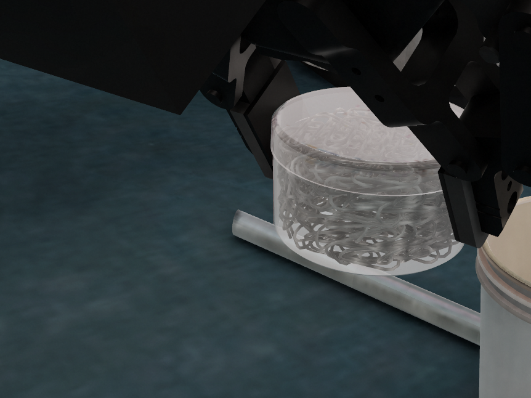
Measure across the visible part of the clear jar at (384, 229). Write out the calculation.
True size ≈ 5.6 cm
Edge pixels: (273, 206), (463, 246)
Size in pixels = √((463 - 273)² + (246 - 206)²) = 194 px
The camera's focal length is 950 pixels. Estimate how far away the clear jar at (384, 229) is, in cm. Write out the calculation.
Distance from the camera = focal length · true size / size in pixels = 950 · 5.6 / 194 = 27.4 cm
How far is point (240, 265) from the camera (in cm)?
46.8
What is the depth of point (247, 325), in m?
0.423
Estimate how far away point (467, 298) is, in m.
0.450
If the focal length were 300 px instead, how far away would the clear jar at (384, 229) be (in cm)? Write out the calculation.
Distance from the camera = focal length · true size / size in pixels = 300 · 5.6 / 194 = 8.7 cm
